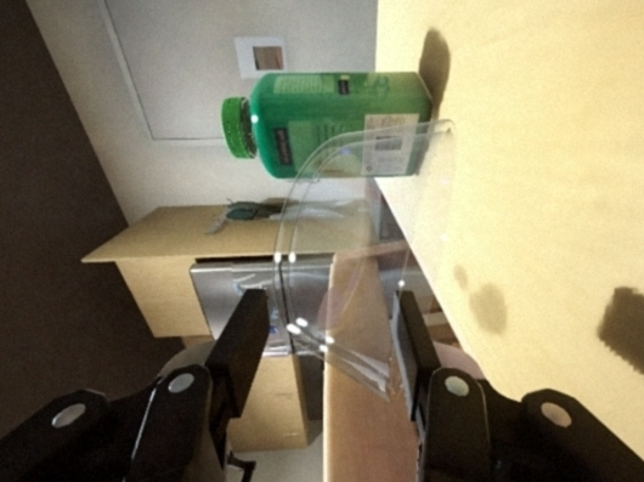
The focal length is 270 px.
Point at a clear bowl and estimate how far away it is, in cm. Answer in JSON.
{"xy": [373, 203], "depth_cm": 9.6}
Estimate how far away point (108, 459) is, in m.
0.056
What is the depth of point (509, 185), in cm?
14.0
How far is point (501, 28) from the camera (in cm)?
14.2
